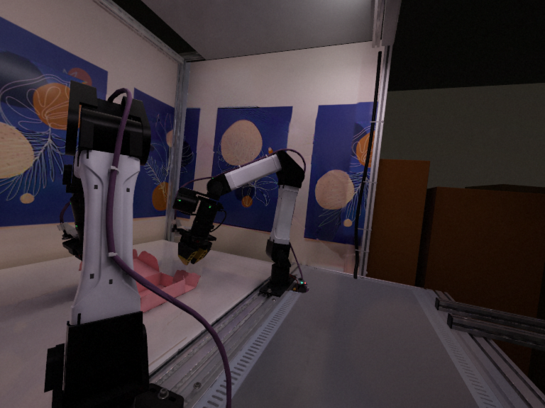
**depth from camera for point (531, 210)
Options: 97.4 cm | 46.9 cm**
97.4 cm

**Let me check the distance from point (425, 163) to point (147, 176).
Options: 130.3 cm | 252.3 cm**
130.3 cm

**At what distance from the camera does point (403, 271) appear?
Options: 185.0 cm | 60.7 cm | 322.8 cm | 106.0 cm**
106.0 cm

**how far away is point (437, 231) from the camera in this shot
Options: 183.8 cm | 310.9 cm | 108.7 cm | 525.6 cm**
108.7 cm

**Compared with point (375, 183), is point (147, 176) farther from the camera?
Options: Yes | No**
Yes

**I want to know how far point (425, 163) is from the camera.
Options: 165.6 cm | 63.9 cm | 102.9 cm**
102.9 cm

